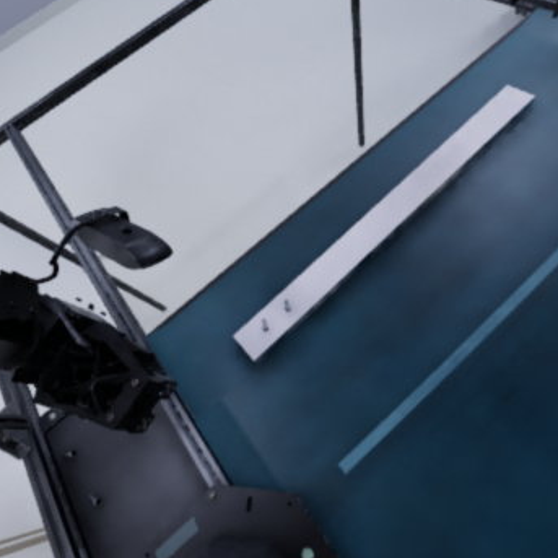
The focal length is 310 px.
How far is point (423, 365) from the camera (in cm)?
34.5
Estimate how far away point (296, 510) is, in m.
0.29
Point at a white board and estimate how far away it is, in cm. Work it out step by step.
Pixel: (397, 217)
Opposite edges: (245, 349), (525, 91)
Size in pixels = √((525 - 245)² + (349 - 91)²) = 381 px
True size ≈ 53.6 cm
Depth = focal length × true size / size in pixels = 310 × 53.6 / 381 = 43.6 cm
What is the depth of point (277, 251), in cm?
44.0
